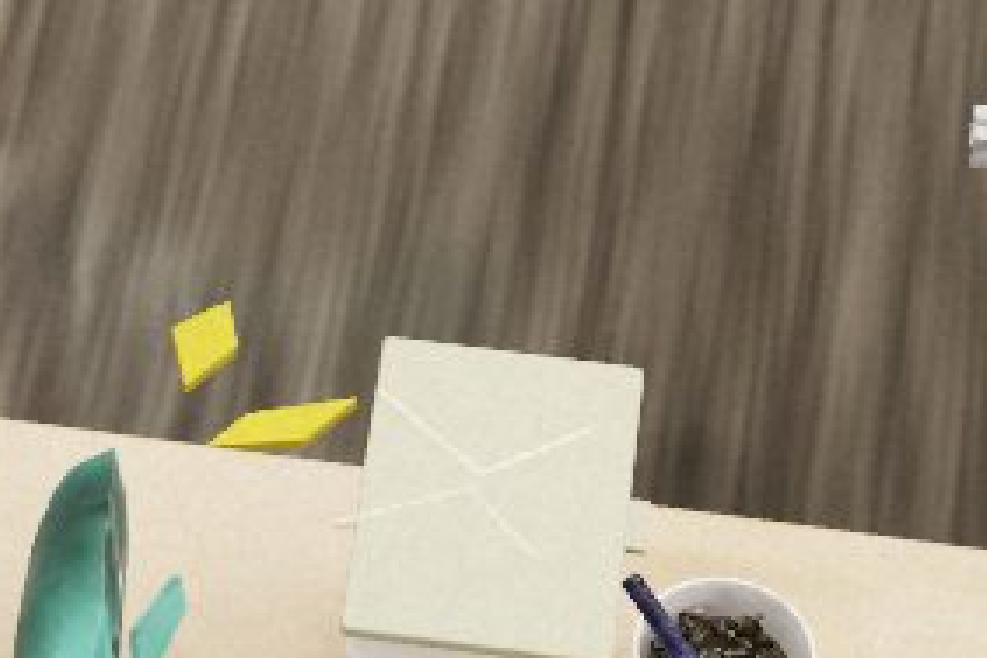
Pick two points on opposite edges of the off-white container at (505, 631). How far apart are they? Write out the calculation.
True span ≈ 11.3 cm
Edges: (347, 577), (619, 611)
Span in pixels = √((619 − 347)² + (611 − 577)²) = 274 px
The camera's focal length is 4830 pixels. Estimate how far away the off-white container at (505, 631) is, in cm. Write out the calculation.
Distance from the camera = focal length × true span / span in pixels = 4830 × 11.3 / 274 = 199.2 cm
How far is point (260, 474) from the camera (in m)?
2.219
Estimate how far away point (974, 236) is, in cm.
370.3
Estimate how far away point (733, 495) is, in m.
3.533
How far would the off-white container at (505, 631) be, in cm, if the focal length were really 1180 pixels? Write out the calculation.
Distance from the camera = focal length × true span / span in pixels = 1180 × 11.3 / 274 = 48.7 cm
